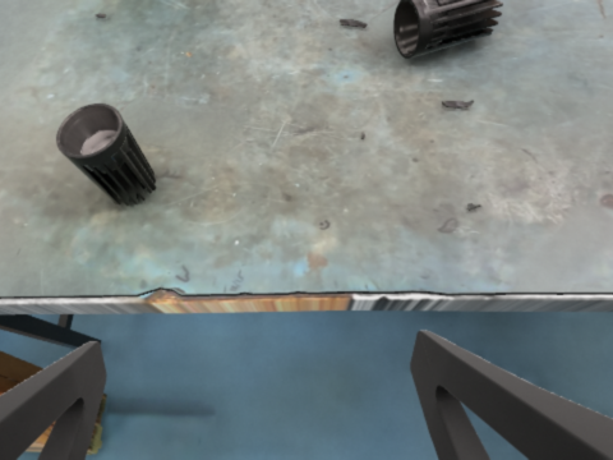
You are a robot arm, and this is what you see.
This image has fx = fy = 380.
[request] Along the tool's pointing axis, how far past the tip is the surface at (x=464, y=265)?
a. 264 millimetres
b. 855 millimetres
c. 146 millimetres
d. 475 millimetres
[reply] c.
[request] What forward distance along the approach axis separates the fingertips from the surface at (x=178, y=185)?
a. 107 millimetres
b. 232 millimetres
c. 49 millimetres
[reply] b.
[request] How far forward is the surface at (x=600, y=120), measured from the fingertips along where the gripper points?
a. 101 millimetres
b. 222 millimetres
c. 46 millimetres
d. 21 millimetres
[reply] b.
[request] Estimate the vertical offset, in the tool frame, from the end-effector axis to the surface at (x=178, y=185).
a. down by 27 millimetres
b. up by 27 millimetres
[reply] a.
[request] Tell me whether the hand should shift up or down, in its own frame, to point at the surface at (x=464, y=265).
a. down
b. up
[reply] a.
